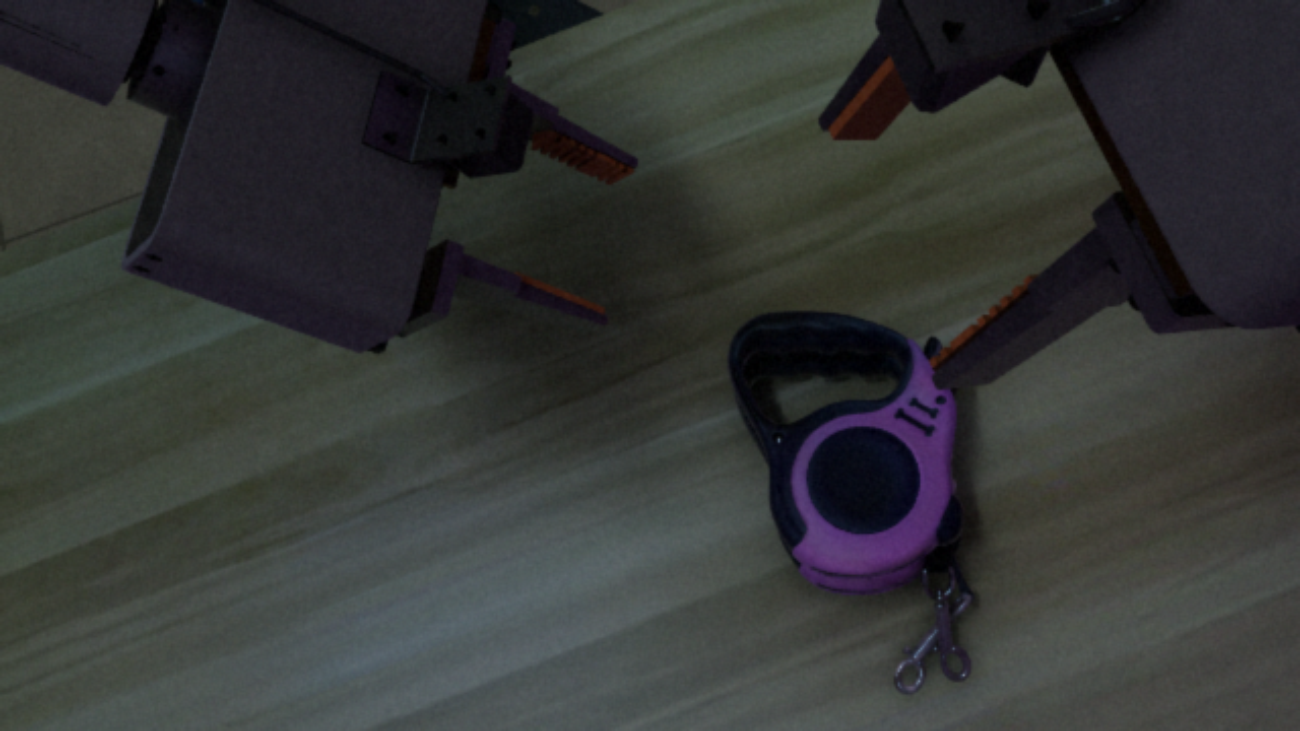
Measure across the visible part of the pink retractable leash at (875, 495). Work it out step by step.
Real size ≈ 7.9 cm
Edges: (770, 501), (954, 492)
Apparent size = √((954 - 770)² + (501 - 492)²) = 184 px
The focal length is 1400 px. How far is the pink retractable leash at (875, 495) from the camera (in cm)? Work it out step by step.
Distance from the camera = focal length × real size / apparent size = 1400 × 7.9 / 184 = 60.1 cm
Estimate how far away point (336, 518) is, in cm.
69.4
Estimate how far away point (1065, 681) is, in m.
0.62
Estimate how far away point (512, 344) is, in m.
0.71
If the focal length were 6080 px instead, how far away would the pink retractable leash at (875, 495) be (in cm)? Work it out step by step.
Distance from the camera = focal length × real size / apparent size = 6080 × 7.9 / 184 = 261.0 cm
